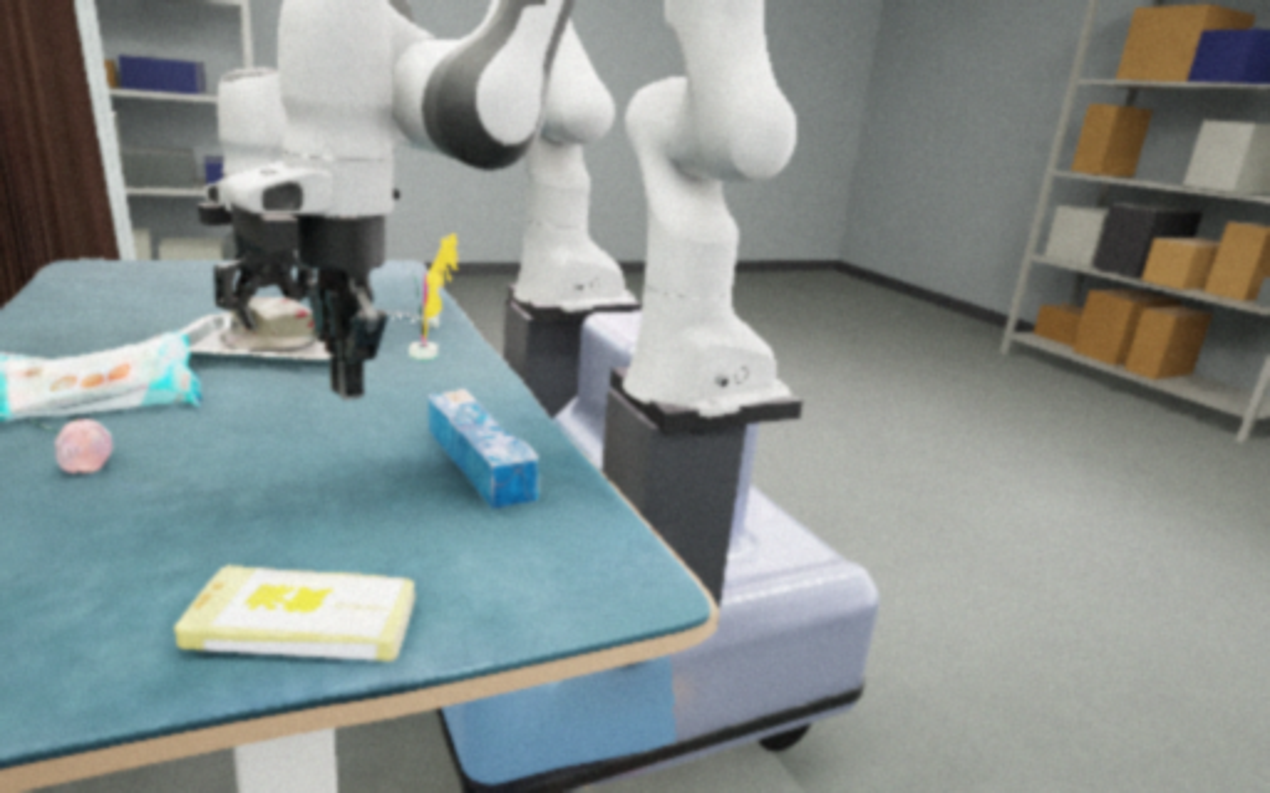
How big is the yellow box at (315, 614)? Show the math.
Actual span ≈ 15.1 cm
Endpoints: (191, 606), (408, 620)
Span in pixels = √((408 − 191)² + (620 − 606)²) = 217 px
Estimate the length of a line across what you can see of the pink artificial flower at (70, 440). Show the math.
Actual span ≈ 5.0 cm
Endpoints: (70, 421), (72, 472)
Span in pixels = √((72 − 70)² + (472 − 421)²) = 51 px
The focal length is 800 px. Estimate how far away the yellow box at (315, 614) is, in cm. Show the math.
Depth = focal length × actual span / span in pixels = 800 × 15.1 / 217 = 55.7 cm
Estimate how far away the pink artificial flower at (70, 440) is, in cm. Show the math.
Depth = focal length × actual span / span in pixels = 800 × 5.0 / 51 = 78.4 cm
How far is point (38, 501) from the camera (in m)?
0.71
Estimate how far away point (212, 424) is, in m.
0.89
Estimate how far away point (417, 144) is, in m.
0.71
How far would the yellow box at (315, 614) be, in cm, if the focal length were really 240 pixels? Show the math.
Depth = focal length × actual span / span in pixels = 240 × 15.1 / 217 = 16.7 cm
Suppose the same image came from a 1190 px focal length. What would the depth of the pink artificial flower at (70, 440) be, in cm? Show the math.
Depth = focal length × actual span / span in pixels = 1190 × 5.0 / 51 = 116.7 cm
